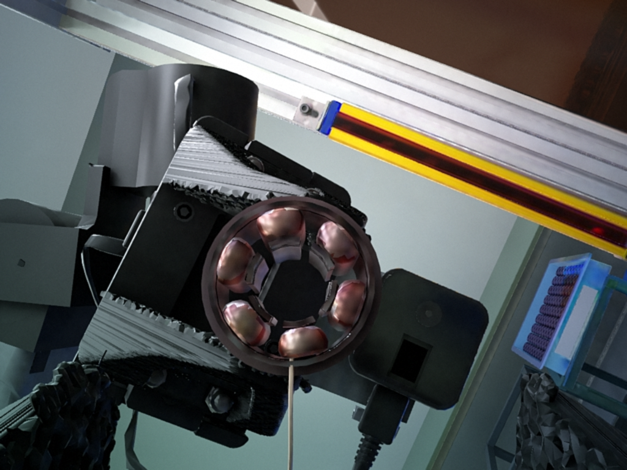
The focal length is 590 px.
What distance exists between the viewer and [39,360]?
0.279 metres

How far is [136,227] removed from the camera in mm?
229

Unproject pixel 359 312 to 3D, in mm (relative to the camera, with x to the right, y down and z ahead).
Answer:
(9, 15, 112)

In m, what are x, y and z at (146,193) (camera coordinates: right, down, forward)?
(-0.086, -0.021, 0.306)

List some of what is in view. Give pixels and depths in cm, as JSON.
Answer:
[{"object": "copper wound stator", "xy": [251, 223], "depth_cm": 12.1}]

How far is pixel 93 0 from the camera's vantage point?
2.126ft

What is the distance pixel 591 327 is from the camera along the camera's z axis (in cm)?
168.3

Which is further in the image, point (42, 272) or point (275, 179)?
point (42, 272)

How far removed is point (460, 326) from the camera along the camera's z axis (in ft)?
0.698

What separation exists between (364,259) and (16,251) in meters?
0.208

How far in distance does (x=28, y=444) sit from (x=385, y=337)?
154 mm

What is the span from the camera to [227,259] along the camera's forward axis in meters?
0.113

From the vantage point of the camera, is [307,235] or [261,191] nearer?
[261,191]

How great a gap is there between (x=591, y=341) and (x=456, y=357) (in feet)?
5.461

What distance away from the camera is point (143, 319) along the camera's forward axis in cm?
15.5

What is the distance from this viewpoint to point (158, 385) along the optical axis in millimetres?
176

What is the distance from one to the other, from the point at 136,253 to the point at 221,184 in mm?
47

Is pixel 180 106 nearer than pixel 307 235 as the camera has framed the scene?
No
